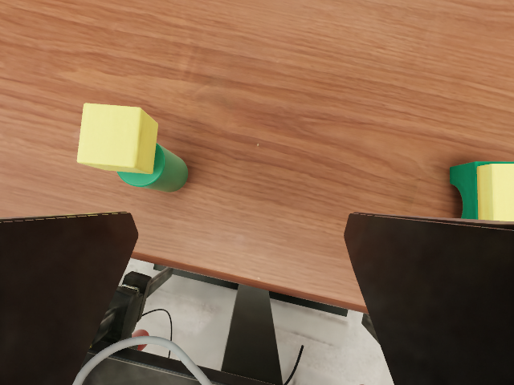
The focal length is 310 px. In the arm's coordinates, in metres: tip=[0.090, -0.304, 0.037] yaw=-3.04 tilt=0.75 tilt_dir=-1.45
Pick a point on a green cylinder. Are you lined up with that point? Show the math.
Green cylinder: pixel (164, 172)
Going straight down, the gripper lands at: (251, 214)
Error right in the image ≈ -0.050 m
Error up in the image ≈ 0.026 m
Image right, in the arm's axes = (cos(yaw), sin(yaw)) = (cos(-3.04), sin(-3.04)) = (-0.995, -0.101)
Image up, in the arm's axes = (-sin(yaw), cos(yaw)) = (0.101, -0.995)
Move = error right * image right + error up * image up = -0.050 * (-0.995, -0.101) + 0.026 * (0.101, -0.995) = (0.052, -0.021) m
Target = tip + move = (0.090, -0.304) + (0.052, -0.021) = (0.142, -0.325) m
Length of the move = sqrt(0.052^2 + (-0.021)^2) = 0.056 m
Lined up (within 0.02 m)? 0.056 >= 0.02, so no
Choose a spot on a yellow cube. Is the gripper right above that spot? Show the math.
Yellow cube: pixel (107, 145)
Going straight down, the gripper lands at: (251, 214)
Error right in the image ≈ -0.068 m
Error up in the image ≈ 0.036 m
Image right, in the arm's axes = (cos(yaw), sin(yaw)) = (cos(-3.04), sin(-3.04)) = (-0.995, -0.101)
Image up, in the arm's axes = (-sin(yaw), cos(yaw)) = (0.101, -0.995)
Move = error right * image right + error up * image up = -0.068 * (-0.995, -0.101) + 0.036 * (0.101, -0.995) = (0.071, -0.029) m
Target = tip + move = (0.090, -0.304) + (0.071, -0.029) = (0.161, -0.333) m
Length of the move = sqrt(0.071^2 + (-0.029)^2) = 0.077 m
Lined up (within 0.02 m)? 0.077 >= 0.02, so no
